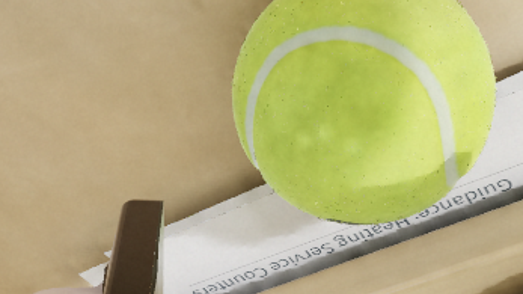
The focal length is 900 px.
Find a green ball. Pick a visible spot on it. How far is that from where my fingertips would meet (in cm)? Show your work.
Where the fingertips would meet: at (398, 219), depth ≈ 17.1 cm
Green ball: at (359, 115), depth ≈ 20.3 cm
Forward = object depth − fingertip depth = 20.3 − 17.1 = 3.2 cm
Right of the fingertips ≈ -0.3 cm
Down from the fingertips ≈ -2.1 cm
Distance = √(forward² + right² + down²) = √(3.2² + (-0.3)² + (-2.1)²) = 3.8 cm
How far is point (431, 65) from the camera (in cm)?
20.5
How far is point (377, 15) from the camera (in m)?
0.206
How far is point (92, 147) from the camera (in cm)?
29.7
